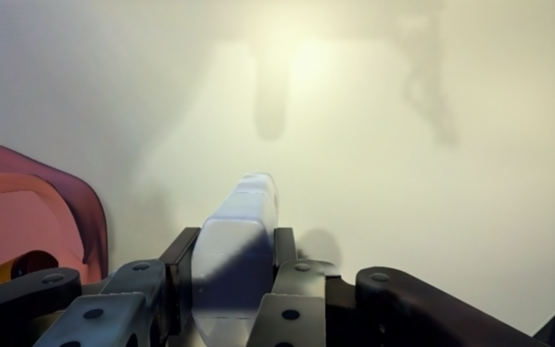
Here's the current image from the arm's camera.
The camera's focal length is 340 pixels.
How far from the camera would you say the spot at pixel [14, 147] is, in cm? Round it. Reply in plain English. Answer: 33 cm or so.
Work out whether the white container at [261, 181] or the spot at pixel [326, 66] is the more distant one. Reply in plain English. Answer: The spot at pixel [326, 66].
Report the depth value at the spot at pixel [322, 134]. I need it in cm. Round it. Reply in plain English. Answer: 33 cm.
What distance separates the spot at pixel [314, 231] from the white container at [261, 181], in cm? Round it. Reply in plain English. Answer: Around 18 cm, point to point.
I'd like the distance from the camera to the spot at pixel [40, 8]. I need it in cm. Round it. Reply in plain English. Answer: Approximately 31 cm.
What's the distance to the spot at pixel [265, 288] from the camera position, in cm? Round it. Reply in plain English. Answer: Maybe 11 cm.
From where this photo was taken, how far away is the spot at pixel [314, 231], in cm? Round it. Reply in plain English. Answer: Its depth is about 34 cm.
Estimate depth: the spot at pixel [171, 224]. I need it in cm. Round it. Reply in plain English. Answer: It's roughly 34 cm from the lens.
